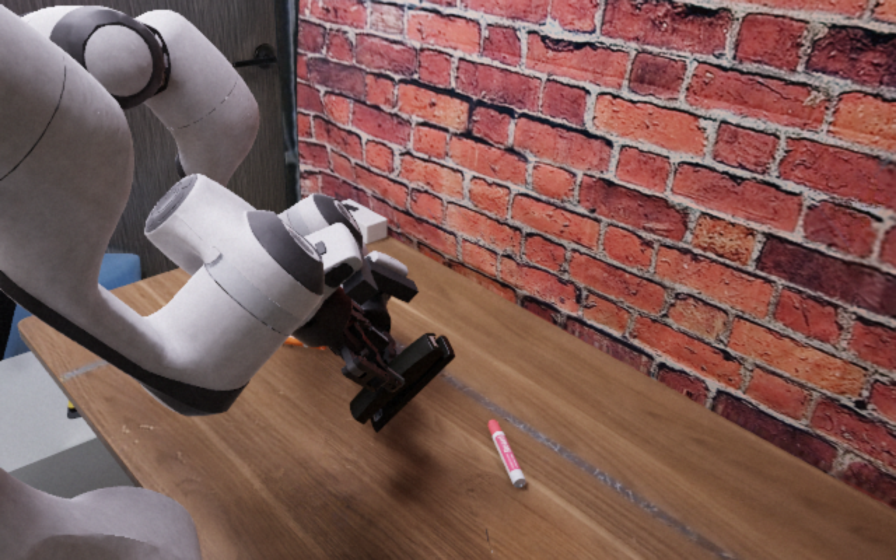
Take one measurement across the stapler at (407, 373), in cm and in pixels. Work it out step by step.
True size ~ 15.5 cm
Edge pixels: (358, 421), (446, 336)
Size in pixels = sqrt((446 - 358)**2 + (421 - 336)**2) = 122 px
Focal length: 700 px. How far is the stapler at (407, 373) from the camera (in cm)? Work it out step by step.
Depth = focal length * true size / size in pixels = 700 * 15.5 / 122 = 88.9 cm
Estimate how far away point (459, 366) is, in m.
1.183
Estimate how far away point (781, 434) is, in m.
1.059
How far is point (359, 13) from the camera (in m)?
1.400
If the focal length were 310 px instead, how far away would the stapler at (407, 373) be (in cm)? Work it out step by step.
Depth = focal length * true size / size in pixels = 310 * 15.5 / 122 = 39.4 cm
